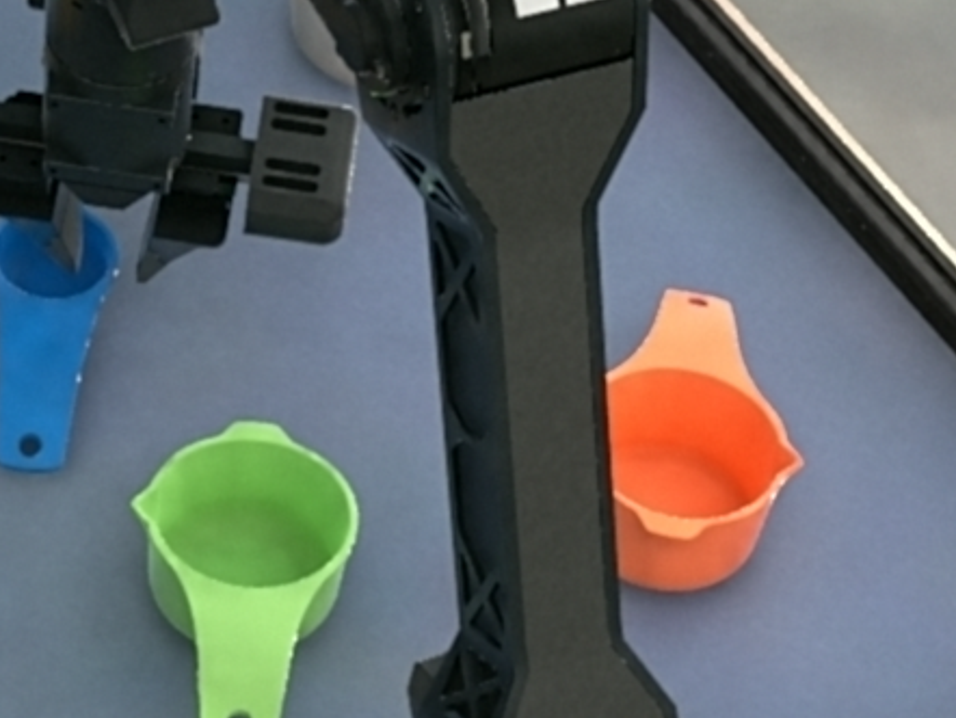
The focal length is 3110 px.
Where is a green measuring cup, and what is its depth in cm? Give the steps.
Position in the image: (260, 578)
Endpoints: (164, 615), (348, 556)
Apparent span = sqrt((348 - 164)**2 + (615 - 556)**2) = 193 px
Physical span ~ 7.6 cm
Distance from the camera = focal length * physical span / apparent span = 3110 * 7.6 / 193 = 122.5 cm
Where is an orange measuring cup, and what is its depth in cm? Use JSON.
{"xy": [701, 440], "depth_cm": 128.3}
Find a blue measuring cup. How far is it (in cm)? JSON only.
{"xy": [27, 301], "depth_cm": 126.8}
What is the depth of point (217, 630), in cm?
113.8
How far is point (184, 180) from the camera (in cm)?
121.2
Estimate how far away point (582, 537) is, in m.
0.939
